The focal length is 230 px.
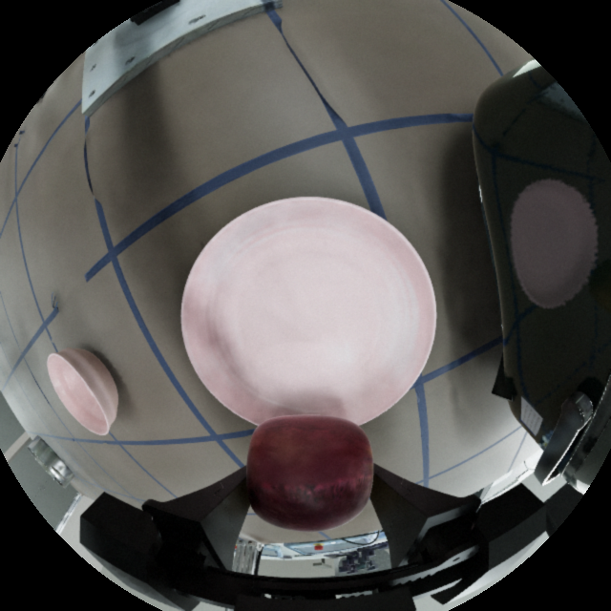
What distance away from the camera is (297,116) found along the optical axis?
0.140m

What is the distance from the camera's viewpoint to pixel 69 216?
0.157 m

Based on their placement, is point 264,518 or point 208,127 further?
point 208,127

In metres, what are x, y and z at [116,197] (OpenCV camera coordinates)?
(-0.183, -0.105, 0.156)

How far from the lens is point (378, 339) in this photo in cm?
18.9

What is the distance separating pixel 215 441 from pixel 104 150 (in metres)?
0.362

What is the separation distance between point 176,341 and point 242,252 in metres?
0.113

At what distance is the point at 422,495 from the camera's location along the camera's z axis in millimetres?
67

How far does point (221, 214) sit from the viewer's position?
0.165m

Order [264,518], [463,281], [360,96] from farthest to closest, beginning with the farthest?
[463,281]
[360,96]
[264,518]

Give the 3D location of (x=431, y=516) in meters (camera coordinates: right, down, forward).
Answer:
(0.046, 0.077, 0.051)

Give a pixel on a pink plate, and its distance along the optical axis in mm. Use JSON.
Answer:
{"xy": [256, 331], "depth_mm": 188}

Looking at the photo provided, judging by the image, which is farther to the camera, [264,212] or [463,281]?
[463,281]

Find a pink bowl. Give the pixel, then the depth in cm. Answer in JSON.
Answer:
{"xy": [90, 374], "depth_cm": 16.6}

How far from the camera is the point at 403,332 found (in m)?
0.182

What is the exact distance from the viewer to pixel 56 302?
18.9cm

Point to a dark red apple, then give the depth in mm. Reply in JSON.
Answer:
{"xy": [308, 461], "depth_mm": 92}

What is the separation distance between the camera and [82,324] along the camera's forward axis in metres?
0.197

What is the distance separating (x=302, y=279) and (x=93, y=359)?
0.258 meters

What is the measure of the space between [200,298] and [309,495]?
151 millimetres
